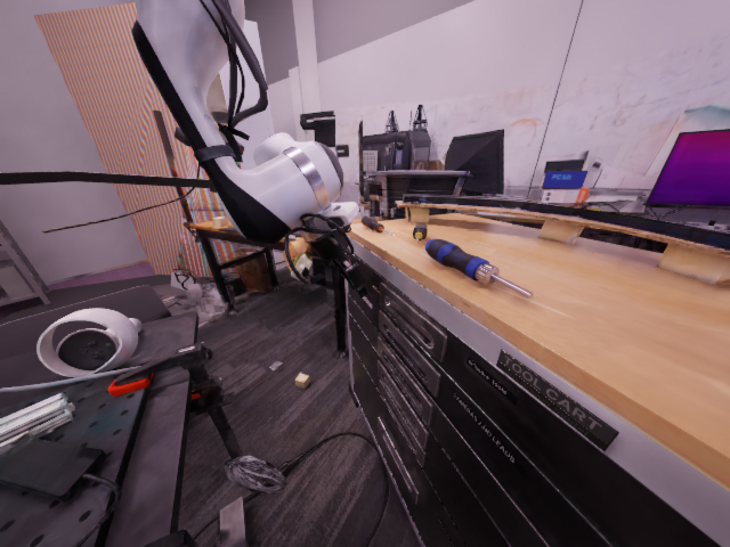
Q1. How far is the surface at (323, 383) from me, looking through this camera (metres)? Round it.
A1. 1.18 metres

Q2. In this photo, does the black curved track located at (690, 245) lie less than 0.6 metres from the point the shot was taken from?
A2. yes

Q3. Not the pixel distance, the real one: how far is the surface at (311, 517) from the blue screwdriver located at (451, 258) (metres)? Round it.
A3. 0.96 metres

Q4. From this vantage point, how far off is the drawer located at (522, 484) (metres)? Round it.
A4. 0.25 metres

